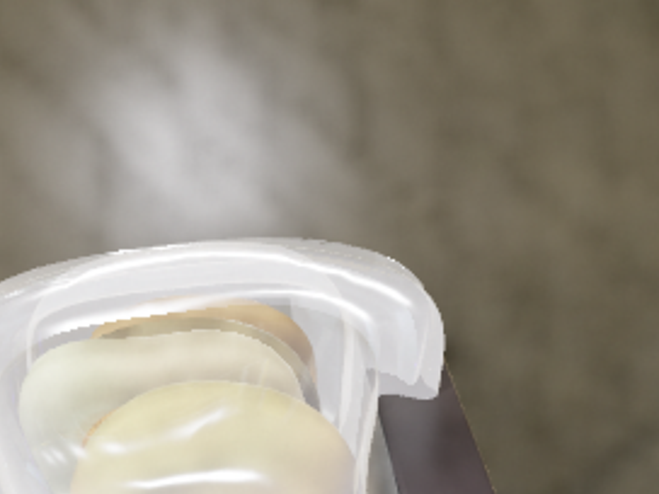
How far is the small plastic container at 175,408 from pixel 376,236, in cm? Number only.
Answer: 5.5
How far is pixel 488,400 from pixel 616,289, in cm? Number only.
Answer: 2.3
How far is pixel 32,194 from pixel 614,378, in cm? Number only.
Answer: 8.3
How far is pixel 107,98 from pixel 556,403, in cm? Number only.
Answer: 7.5
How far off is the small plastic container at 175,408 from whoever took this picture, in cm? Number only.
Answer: 6.1
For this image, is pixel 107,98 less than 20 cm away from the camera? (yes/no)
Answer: yes
